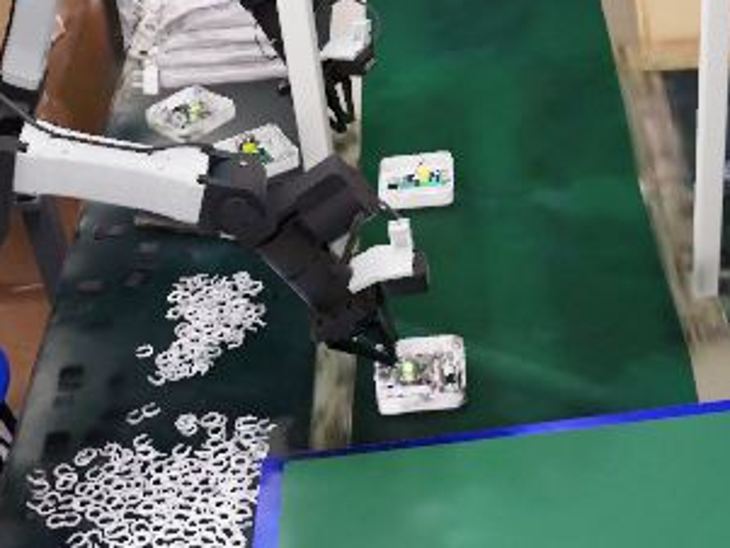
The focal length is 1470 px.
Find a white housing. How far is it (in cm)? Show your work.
Pixel: (200, 107)
Opposite edges: (156, 130), (224, 97)
Span in the image = sqrt((224 - 156)^2 + (130 - 97)^2) = 76 px
Actual span: about 11.5 cm
Depth = focal length * actual span / span in the image = 1470 * 11.5 / 76 = 222.4 cm
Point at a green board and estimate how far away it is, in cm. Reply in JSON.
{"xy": [631, 534], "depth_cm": 141.6}
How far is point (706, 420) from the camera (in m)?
1.520
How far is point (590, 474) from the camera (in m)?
1.485
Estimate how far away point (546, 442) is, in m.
1.529
